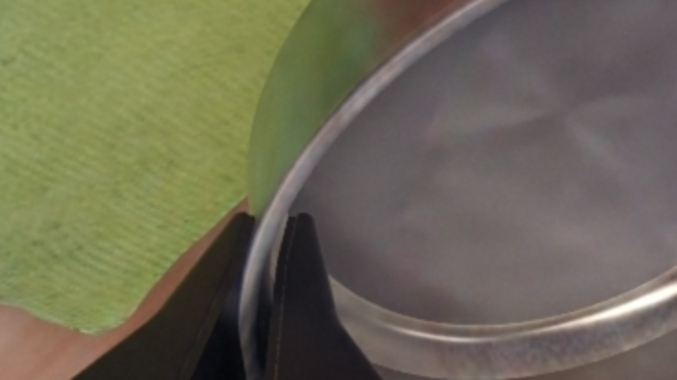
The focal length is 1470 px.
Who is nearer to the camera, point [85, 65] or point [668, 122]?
Point [668, 122]

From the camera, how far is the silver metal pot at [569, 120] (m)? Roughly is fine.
0.19m

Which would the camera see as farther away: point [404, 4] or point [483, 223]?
Point [483, 223]

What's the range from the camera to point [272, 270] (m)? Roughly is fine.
0.19m

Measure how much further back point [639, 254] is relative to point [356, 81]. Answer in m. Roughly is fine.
0.06m

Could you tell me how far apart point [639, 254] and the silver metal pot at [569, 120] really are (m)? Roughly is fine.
0.03m

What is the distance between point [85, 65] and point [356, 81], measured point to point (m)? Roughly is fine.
0.10m

